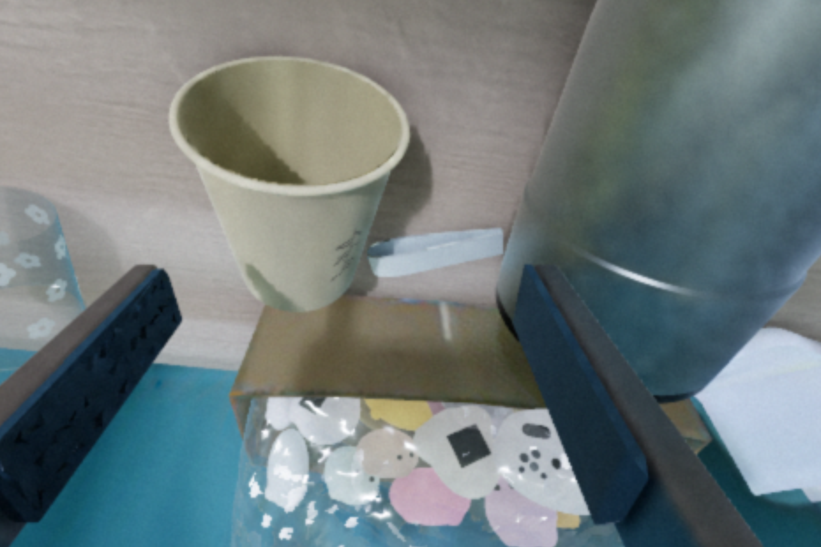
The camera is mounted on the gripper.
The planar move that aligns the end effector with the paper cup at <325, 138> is 16 mm left and 23 mm up.
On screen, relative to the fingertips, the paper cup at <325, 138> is higher.
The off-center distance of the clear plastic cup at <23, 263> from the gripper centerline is 156 mm left.
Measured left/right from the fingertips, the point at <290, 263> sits 23 mm left.
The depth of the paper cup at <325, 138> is 164 mm.
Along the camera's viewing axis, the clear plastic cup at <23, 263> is 173 mm out.
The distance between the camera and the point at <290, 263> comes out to 133 mm.
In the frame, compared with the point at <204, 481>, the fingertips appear higher.
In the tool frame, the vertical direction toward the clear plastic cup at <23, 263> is down.
